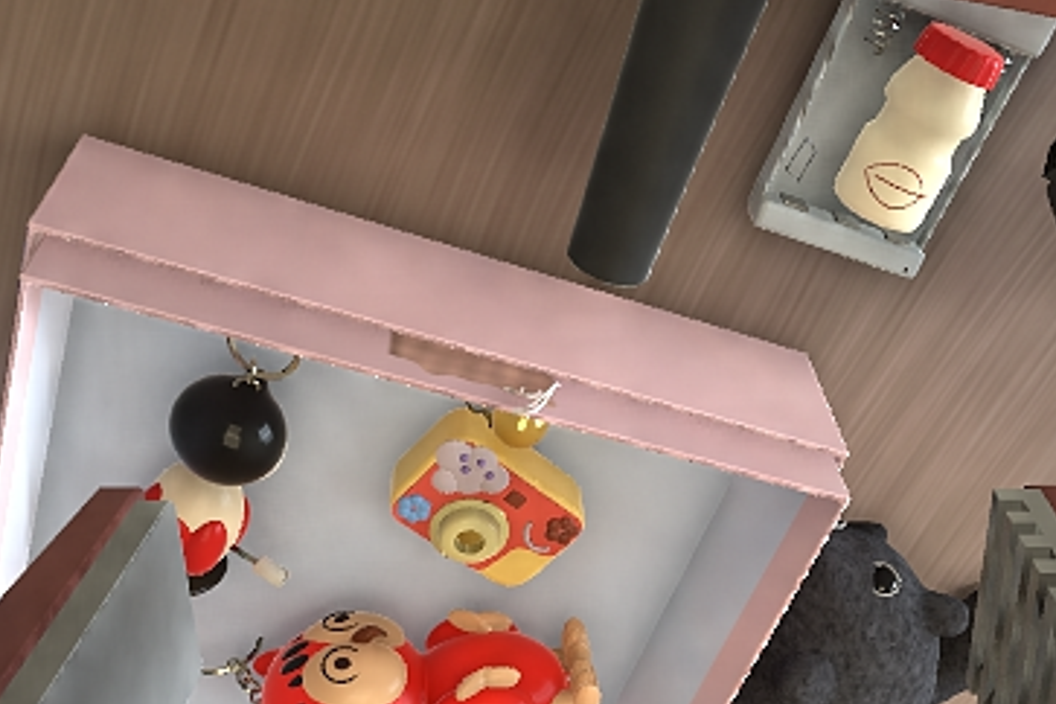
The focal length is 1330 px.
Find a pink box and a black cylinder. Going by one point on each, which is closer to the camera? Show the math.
Pink box: pixel (100, 205), depth ≈ 29.6 cm
Black cylinder: pixel (690, 18), depth ≈ 22.6 cm
Depths: 22.6 < 29.6
Closer: black cylinder
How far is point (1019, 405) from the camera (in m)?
0.40
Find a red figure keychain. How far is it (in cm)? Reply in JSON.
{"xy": [336, 688], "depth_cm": 37.4}
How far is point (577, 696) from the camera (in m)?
0.39
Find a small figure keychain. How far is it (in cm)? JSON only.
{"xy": [205, 429], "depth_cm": 33.7}
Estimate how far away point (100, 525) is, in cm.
10.8
